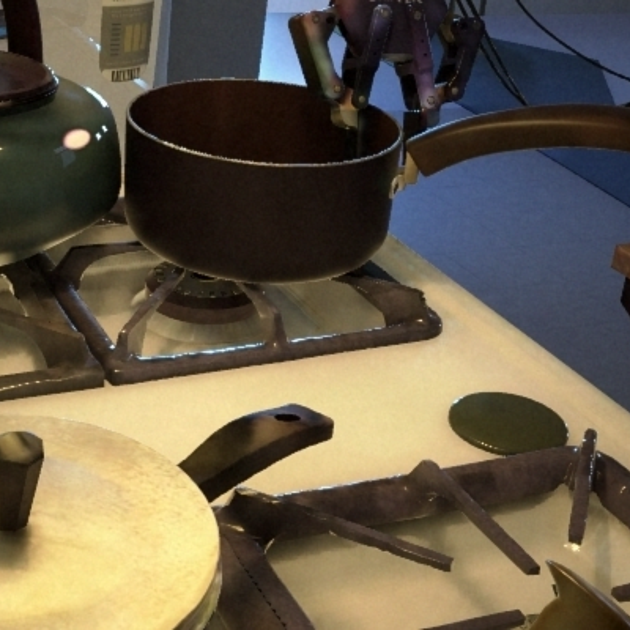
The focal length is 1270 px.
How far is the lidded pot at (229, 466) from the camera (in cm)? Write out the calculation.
Actual span ≈ 2.6 cm
Edges: (241, 416), (268, 467)
Span in pixels = √((268 − 241)² + (467 − 416)²) = 58 px
Depth = focal length × actual span ÷ span in pixels = 1270 × 2.6 ÷ 58 = 56.9 cm
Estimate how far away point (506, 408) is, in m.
0.730
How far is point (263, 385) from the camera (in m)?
0.752
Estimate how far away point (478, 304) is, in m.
0.858
